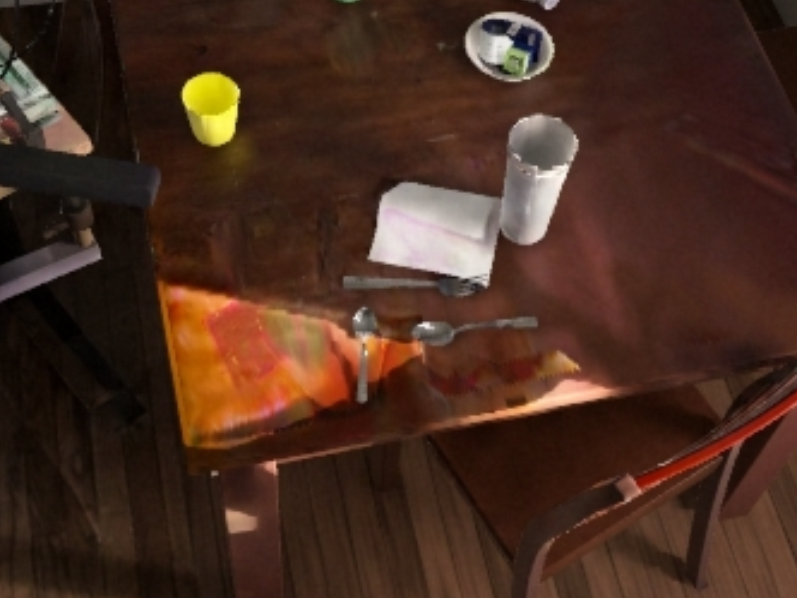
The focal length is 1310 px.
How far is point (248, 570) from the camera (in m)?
2.019
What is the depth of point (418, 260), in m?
1.814
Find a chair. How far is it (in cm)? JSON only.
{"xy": [536, 476], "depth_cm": 198.4}
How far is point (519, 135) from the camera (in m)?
1.751
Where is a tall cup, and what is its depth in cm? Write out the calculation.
Position in the image: (531, 190)
Edges: (506, 175), (561, 184)
Apparent size = √((561 − 506)² + (184 − 175)²) = 56 px
Real size ≈ 7.3 cm
Distance from the camera = focal length × real size / apparent size = 1310 × 7.3 / 56 = 170.8 cm
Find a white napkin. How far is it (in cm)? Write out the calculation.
Position in the image: (423, 212)
Edges: (377, 216), (496, 242)
Apparent size = √((496 − 377)² + (242 − 216)²) = 122 px
Real size ≈ 17.1 cm
Distance from the camera = focal length × real size / apparent size = 1310 × 17.1 / 122 = 183.6 cm
